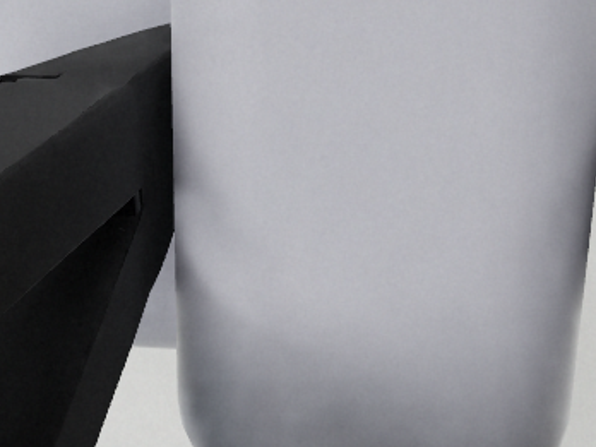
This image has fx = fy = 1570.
Is the camera closer to pixel column 139, row 285 than to pixel column 507, row 33? (yes/no)
no
Can you tell how far pixel column 271, row 259 is from the camera? In cm, please. Just the number.
14.0
Work out which of pixel column 95, row 305 and pixel column 576, row 415 is closer to the camera.
pixel column 95, row 305
Find the depth of pixel column 386, row 362. In cm, please. Just the number.
14.4
How far away from the viewer does pixel column 434, row 52 sit? In cm, please. Just the number.
13.1
Compute the norm of the vector from pixel column 576, row 415 to pixel column 139, row 285. In cm, please. Just the number.
16.7
How far from pixel column 386, row 362 is pixel column 95, row 305? In cm, please. Just the number.
2.7
